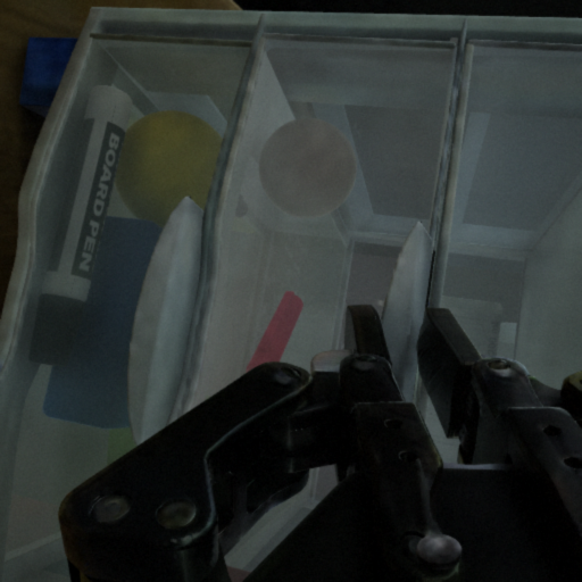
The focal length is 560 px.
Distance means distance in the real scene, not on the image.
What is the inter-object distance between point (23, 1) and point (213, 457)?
0.28 m

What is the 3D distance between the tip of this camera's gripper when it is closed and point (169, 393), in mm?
79

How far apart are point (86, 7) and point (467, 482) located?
0.34 metres

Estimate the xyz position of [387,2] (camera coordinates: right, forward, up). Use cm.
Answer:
(18.9, 111.1, 56.8)

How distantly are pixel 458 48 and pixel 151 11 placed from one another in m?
0.13

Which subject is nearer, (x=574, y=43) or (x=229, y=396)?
(x=229, y=396)

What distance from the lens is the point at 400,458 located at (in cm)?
9.0

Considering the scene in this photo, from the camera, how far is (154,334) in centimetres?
18.7

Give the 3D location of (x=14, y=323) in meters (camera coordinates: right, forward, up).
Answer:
(-0.108, 0.220, -0.013)

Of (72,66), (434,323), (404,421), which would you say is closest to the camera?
(404,421)

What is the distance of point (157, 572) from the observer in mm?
79

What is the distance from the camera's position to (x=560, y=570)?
0.08 metres

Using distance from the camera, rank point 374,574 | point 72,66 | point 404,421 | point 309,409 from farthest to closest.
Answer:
point 72,66 → point 309,409 → point 404,421 → point 374,574

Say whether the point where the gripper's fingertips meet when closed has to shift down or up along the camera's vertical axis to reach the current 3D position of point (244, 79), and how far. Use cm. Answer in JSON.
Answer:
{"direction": "up", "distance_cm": 9.6}

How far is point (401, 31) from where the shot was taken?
0.713ft

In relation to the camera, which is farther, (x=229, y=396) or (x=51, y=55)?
(x=51, y=55)

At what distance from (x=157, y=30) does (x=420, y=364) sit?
185mm

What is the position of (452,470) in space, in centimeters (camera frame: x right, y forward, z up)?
(2.8, 9.7, -3.1)

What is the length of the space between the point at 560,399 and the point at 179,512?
0.291 ft

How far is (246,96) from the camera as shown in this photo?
8.45 inches

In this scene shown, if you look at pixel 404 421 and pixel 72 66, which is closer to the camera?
pixel 404 421

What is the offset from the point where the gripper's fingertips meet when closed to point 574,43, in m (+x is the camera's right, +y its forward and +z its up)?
(0.073, 0.034, 0.104)

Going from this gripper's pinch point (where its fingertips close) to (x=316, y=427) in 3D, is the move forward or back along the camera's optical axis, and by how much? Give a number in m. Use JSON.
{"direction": "back", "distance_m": 0.048}

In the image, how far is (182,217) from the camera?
195 millimetres

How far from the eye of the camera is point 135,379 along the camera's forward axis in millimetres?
185

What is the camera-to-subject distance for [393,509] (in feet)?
0.26

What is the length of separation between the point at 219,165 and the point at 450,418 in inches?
4.82
